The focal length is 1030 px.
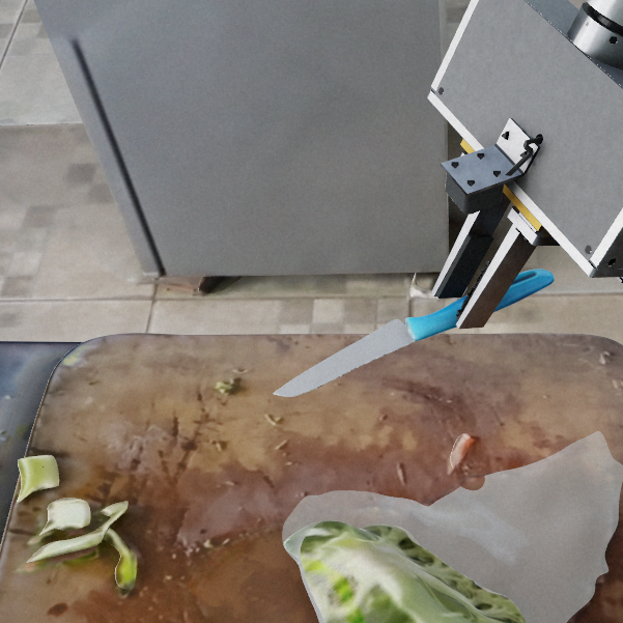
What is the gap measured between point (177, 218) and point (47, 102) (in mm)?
647

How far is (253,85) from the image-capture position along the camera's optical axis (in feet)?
4.589

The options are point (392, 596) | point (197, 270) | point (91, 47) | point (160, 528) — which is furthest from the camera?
point (197, 270)

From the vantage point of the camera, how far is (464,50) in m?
0.574

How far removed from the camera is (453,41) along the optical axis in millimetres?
582

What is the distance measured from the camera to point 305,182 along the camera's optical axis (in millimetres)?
1536

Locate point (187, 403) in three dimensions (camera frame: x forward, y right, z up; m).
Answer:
(0.670, -0.080, -0.059)

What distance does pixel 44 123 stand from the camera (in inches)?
81.45

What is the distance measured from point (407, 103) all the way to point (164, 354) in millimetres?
803

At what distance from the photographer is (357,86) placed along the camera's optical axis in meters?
1.385

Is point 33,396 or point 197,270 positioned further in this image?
point 197,270

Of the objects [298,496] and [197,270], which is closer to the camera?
[298,496]

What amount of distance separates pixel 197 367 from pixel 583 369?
0.251 m

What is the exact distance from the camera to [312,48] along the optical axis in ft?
4.402

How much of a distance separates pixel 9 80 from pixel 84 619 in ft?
5.812

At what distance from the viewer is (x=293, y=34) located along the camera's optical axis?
132.8cm

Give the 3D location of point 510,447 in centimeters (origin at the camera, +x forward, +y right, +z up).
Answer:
(62.1, 12.1, -8.2)
